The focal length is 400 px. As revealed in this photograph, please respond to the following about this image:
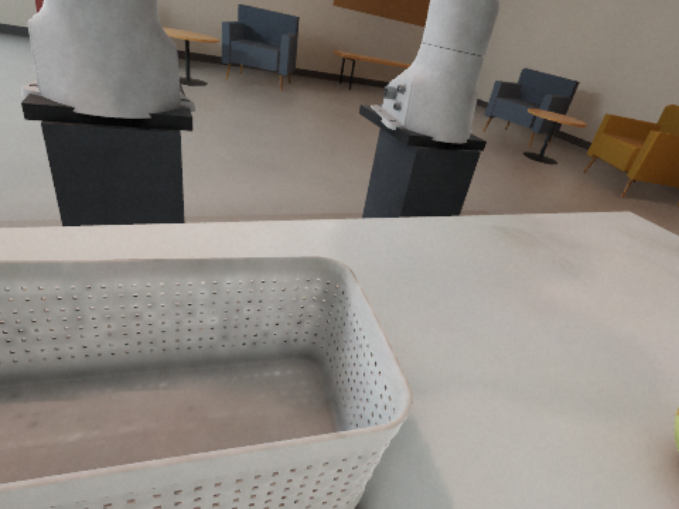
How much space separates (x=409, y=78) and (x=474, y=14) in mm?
136

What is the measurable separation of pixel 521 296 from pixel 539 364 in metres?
0.08

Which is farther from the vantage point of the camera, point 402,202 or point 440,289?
point 402,202

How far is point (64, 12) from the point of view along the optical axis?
1.476 ft

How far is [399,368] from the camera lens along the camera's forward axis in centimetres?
14.1

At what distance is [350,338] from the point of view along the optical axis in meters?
0.18

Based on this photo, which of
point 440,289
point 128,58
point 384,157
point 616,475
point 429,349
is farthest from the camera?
point 384,157

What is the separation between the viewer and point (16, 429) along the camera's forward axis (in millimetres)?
169

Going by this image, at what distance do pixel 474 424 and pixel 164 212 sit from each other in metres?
0.51

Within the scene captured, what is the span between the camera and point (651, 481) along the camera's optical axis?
184 millimetres

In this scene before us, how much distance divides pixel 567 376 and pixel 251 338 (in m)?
0.19

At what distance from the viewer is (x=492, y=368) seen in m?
0.24

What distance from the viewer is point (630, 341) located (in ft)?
0.92

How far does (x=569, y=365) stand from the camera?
24.9 centimetres

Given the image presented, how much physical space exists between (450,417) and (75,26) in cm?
53.3

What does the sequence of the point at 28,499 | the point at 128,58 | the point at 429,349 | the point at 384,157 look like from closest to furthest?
1. the point at 28,499
2. the point at 429,349
3. the point at 128,58
4. the point at 384,157

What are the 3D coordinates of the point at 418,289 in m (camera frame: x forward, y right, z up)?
(0.299, 0.060, -0.026)

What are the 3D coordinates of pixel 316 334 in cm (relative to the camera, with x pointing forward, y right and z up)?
(21.6, -1.2, -4.3)

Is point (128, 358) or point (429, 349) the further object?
point (429, 349)

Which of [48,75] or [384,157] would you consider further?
[384,157]

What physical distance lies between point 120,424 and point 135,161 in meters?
0.43

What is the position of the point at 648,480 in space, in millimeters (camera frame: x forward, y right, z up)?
(185, 152, -111)

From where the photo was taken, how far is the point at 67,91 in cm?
48.2
